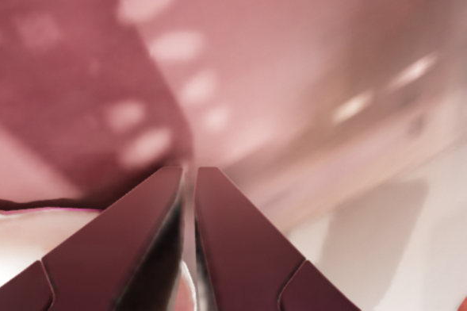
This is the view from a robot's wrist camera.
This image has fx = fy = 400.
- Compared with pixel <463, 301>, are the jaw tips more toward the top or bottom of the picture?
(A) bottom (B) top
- (B)
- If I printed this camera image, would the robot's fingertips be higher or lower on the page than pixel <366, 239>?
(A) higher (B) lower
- (A)
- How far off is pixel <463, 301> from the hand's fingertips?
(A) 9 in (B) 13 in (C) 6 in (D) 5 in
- (A)
